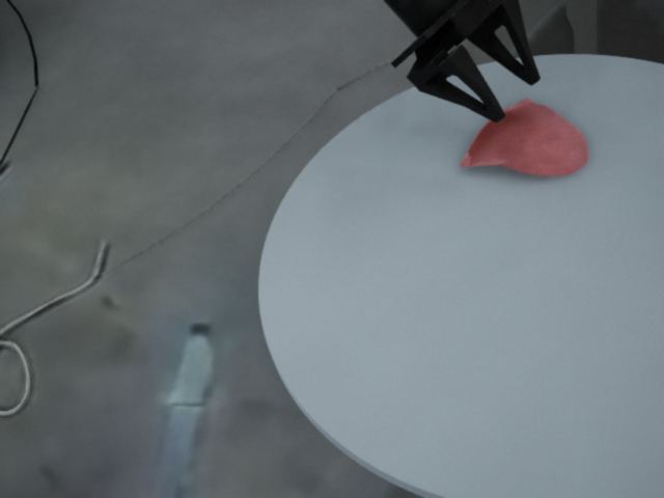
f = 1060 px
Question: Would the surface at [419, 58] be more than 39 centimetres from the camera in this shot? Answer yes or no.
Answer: yes

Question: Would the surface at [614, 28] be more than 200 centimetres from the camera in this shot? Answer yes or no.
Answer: no

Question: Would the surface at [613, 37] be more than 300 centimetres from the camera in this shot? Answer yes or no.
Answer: no

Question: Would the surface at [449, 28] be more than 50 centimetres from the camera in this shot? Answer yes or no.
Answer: yes

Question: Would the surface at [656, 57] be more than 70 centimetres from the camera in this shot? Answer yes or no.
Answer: yes

